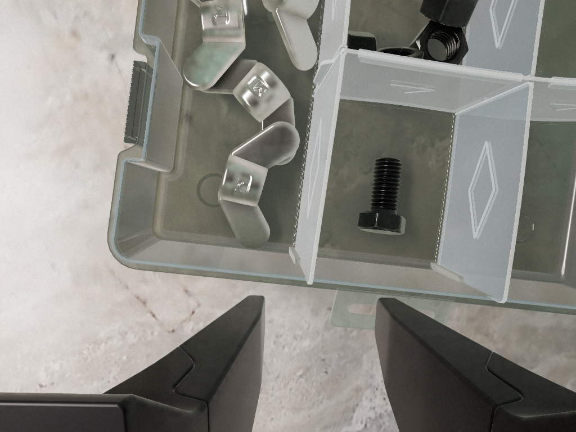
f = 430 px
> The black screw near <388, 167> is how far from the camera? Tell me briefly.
About 181mm from the camera.
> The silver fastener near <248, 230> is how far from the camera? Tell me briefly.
About 183mm from the camera.
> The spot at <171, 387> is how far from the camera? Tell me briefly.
About 60mm from the camera.
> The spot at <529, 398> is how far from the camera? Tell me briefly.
About 58mm from the camera.
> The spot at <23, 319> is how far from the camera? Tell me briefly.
About 186mm from the camera.
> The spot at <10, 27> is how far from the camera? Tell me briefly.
About 180mm from the camera.
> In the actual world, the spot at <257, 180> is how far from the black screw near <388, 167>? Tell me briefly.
My estimate is 56mm.
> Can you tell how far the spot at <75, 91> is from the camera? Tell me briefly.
Its depth is about 184mm.
